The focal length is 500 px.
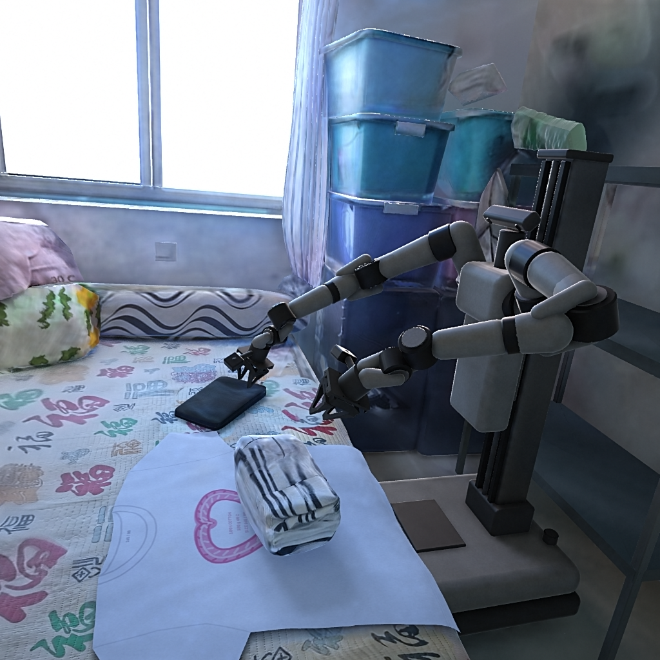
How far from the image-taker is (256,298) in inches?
83.85

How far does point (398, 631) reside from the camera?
0.835 m

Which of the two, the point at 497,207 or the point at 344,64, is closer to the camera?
the point at 497,207

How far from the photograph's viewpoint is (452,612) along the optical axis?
4.034 ft

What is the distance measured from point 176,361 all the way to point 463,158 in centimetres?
130.3

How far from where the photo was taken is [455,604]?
1.216 metres

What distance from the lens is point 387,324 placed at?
194.6 cm

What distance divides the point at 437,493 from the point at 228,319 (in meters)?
1.074

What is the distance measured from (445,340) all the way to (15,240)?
169.7 cm

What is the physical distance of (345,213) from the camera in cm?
195.6

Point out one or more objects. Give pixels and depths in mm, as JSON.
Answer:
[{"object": "striped cloth", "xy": [284, 527], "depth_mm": 921}, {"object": "black rectangular slab", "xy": [222, 411], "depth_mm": 1452}, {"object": "teal storage box", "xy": [402, 153], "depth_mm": 1810}]

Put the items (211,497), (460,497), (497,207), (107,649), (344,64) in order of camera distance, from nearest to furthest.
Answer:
(107,649)
(211,497)
(497,207)
(460,497)
(344,64)

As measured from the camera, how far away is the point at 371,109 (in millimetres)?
1767

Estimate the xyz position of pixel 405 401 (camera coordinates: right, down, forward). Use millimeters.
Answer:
(313, 300, 2078)

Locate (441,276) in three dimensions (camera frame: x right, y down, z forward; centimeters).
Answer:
(45.2, -21.9, 202.4)

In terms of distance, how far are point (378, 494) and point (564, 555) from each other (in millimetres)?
580

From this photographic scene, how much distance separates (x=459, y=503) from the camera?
1.532m

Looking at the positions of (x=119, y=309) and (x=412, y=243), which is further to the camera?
(x=119, y=309)
